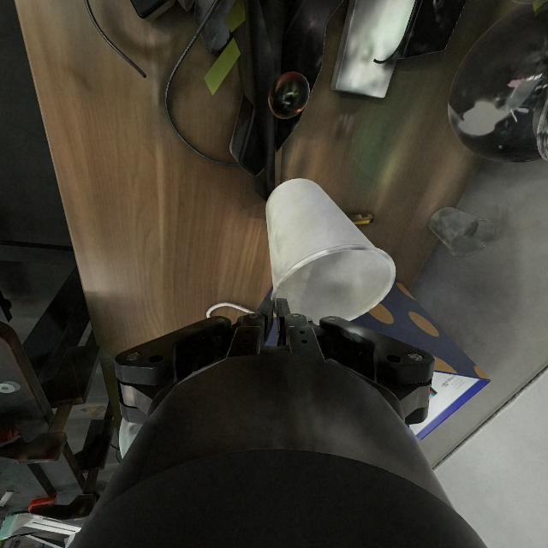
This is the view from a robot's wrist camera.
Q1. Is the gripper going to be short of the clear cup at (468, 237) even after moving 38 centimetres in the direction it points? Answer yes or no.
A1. No

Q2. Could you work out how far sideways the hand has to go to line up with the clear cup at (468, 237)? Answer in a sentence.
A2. With respect to the gripper tips, the lateral displacement of the clear cup at (468, 237) is 32.6 centimetres to the right.

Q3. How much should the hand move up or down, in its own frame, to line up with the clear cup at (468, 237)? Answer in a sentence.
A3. In end-effector coordinates, the vertical delta from the gripper's pointing axis to the clear cup at (468, 237) is 2.9 centimetres up.

